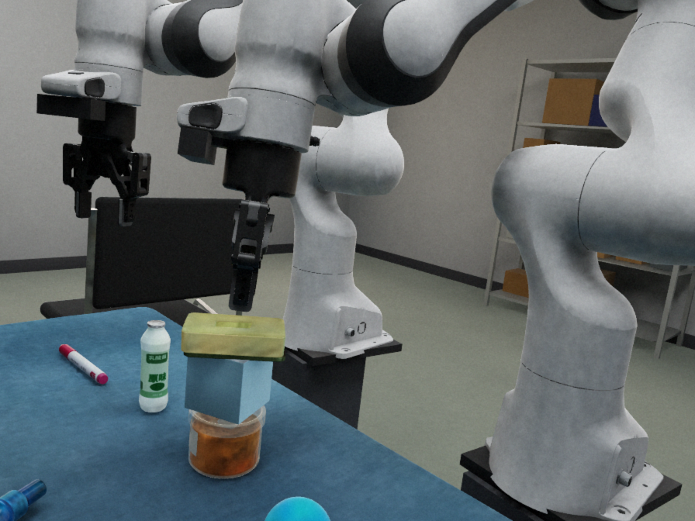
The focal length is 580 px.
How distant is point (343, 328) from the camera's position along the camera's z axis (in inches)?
40.33

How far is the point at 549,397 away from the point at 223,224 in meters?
1.268

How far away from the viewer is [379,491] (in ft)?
2.110

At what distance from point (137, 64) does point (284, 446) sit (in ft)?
1.763

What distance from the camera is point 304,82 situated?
0.557 meters

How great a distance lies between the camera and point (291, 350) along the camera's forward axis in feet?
3.377

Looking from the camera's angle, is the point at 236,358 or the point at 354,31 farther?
the point at 236,358

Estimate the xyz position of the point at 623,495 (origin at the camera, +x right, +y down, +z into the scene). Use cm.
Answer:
(30.9, 26.4, 66.5)

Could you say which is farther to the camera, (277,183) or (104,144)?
(104,144)

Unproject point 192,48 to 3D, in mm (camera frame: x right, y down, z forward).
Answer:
(-199, -273, 738)

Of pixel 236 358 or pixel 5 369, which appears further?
pixel 5 369

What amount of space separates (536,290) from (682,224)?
0.520ft

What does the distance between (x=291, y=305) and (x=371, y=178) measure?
272 millimetres

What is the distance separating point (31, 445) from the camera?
649 mm

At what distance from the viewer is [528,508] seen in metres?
0.646

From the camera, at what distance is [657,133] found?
56.8 cm

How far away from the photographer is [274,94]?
1.769 feet

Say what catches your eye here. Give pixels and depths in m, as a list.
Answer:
- clear jar (220, 457): 0.621 m
- blue cube (230, 398): 0.616 m
- yellow block (254, 336): 0.608 m
